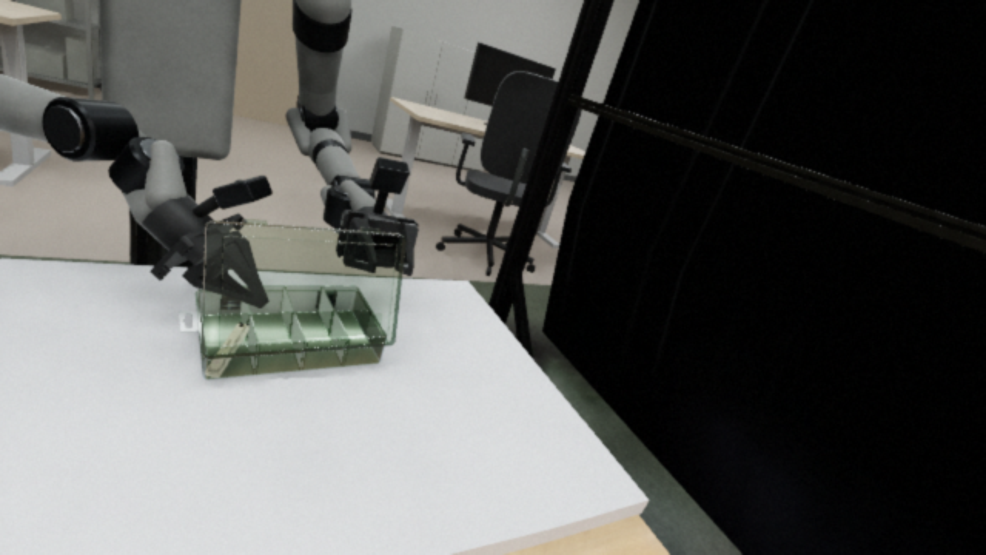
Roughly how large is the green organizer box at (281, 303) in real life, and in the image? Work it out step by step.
Physical size ≈ 24.7 cm
Opposite edges: (196, 297), (398, 312)
Apparent size = √((398 - 196)² + (312 - 297)²) = 203 px
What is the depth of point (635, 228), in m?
1.701
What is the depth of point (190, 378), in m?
0.489
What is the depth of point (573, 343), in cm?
208.6
